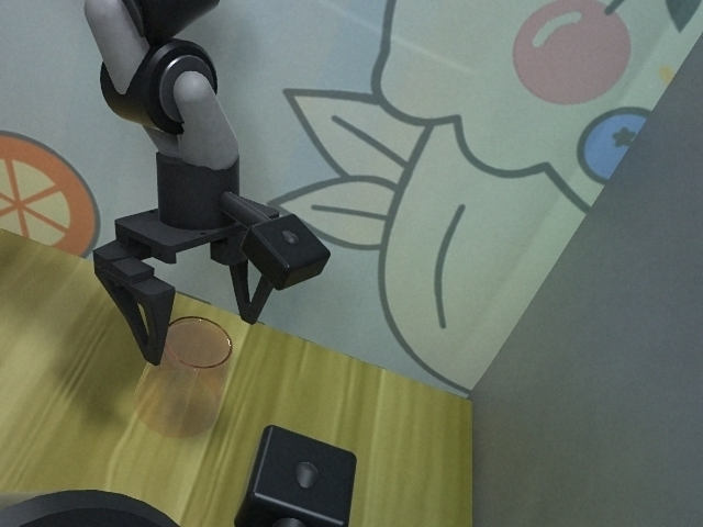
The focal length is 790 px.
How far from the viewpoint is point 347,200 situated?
689 millimetres

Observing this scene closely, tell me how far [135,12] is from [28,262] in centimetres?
34.6

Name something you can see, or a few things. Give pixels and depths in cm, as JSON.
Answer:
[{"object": "pink glass cup", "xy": [167, 389], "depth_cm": 60.2}]

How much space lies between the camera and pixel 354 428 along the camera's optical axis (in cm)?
70.4

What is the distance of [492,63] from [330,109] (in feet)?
0.439

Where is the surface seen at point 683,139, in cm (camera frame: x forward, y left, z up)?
(53.9, -22.8, 8.5)

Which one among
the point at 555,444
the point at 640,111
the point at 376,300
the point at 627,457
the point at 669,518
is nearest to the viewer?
the point at 669,518

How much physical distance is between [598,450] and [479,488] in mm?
203

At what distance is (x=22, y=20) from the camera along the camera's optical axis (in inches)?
24.59

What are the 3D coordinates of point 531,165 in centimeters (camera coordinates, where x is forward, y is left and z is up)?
(64.8, -14.8, 8.1)

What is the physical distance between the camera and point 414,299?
745 millimetres

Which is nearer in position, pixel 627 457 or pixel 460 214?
pixel 627 457

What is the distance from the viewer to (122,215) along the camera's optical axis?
28.63 inches

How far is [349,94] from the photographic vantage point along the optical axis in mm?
630

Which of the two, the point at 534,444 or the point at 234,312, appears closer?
the point at 534,444

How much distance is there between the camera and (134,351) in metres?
0.681

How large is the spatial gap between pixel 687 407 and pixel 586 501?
0.107 metres

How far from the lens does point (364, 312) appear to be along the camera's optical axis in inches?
30.00
